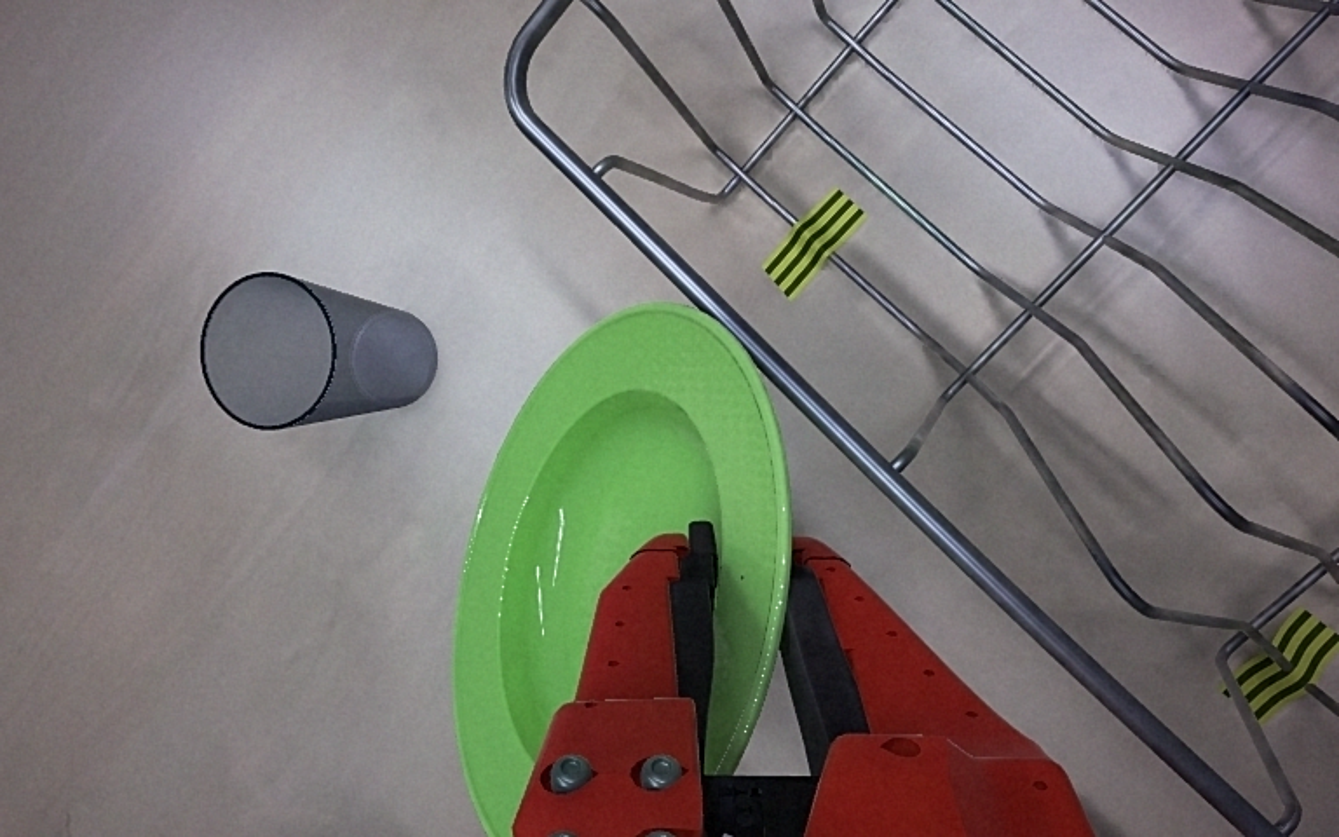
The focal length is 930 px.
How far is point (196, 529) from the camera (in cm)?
35.8
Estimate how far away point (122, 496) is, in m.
0.366
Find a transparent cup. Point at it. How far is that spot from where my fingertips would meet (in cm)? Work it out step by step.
Where the fingertips would meet: at (675, 536), depth ≈ 18.4 cm
Transparent cup: at (373, 351), depth ≈ 28.2 cm
Ahead = object depth - fingertip depth = 28.2 - 18.4 = 9.8 cm
Right of the fingertips ≈ -9.1 cm
Down from the fingertips ≈ -4.4 cm
Straight-line distance = sqrt(ahead^2 + right^2 + down^2) = sqrt(9.8^2 + (-9.1)^2 + (-4.4)^2) = 14.1 cm
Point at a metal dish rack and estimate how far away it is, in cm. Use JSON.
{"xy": [1099, 686], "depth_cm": 18.0}
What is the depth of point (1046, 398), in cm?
28.0
